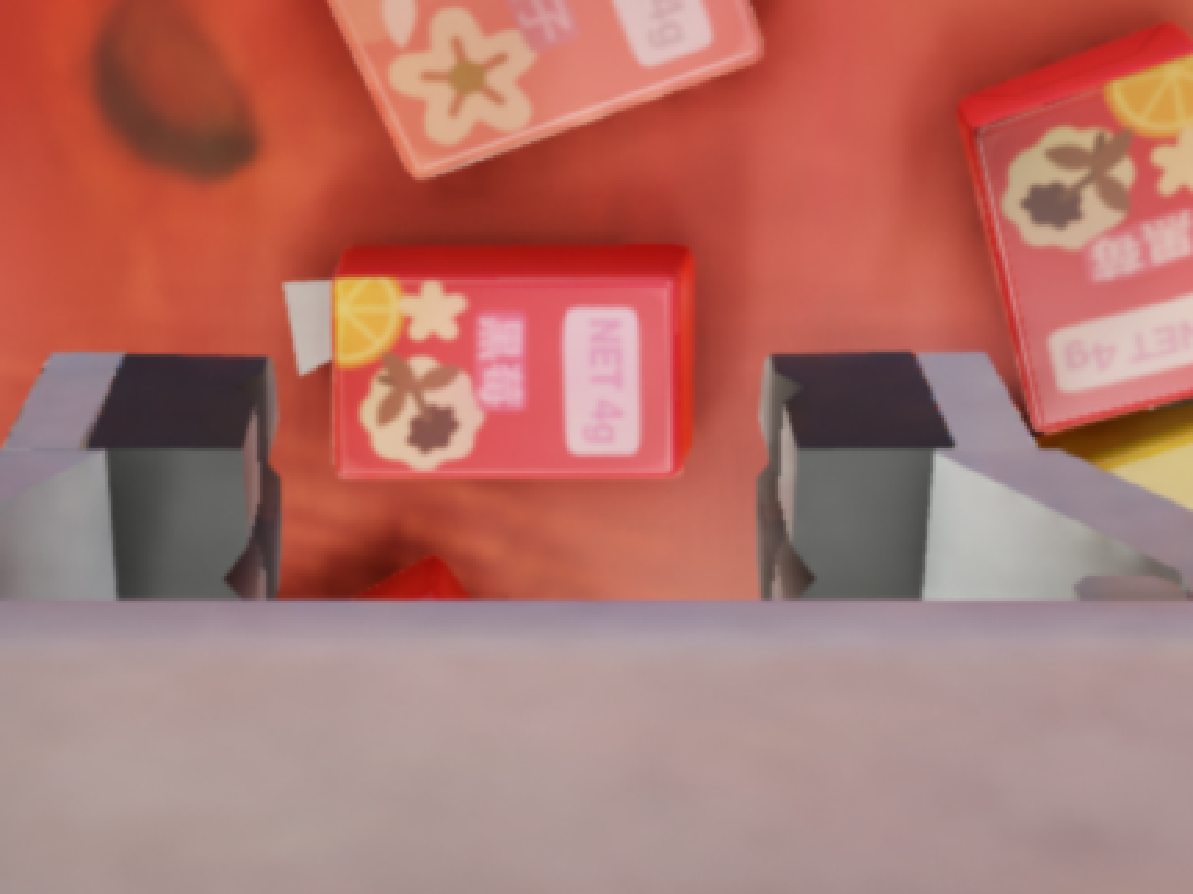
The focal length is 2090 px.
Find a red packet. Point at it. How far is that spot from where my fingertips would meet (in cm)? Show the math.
Where the fingertips would meet: pixel (518, 440), depth ≈ 14.5 cm
Red packet: pixel (524, 394), depth ≈ 14.8 cm
Forward = object depth - fingertip depth = 14.8 - 14.5 = 0.3 cm
Right of the fingertips ≈ 0.0 cm
Down from the fingertips ≈ -0.3 cm
Straight-line distance = √(forward² + right² + down²) = √(0.3² + 0.0² + (-0.3)²) = 0.4 cm
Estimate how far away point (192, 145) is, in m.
0.149
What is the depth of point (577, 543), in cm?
16.1
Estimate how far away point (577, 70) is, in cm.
13.9
